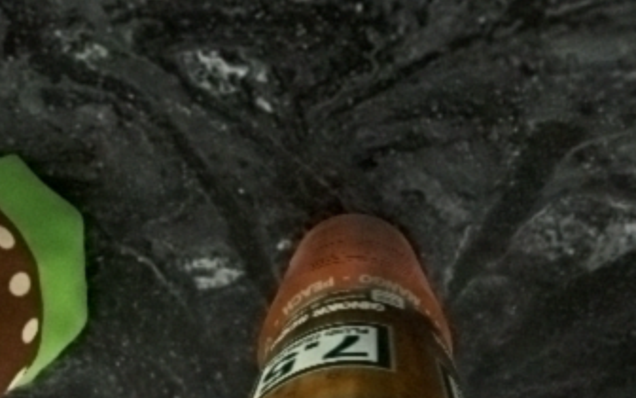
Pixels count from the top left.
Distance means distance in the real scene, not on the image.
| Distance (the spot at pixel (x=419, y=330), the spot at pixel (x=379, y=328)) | 0.016 metres |
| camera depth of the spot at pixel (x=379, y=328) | 0.168 metres |
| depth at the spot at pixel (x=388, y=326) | 0.172 metres |
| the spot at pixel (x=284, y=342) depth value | 0.179 metres |
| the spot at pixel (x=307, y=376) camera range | 0.142 metres |
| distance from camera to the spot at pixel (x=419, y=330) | 0.180 metres |
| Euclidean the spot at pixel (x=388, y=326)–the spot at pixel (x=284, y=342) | 0.027 metres |
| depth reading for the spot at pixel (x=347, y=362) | 0.145 metres |
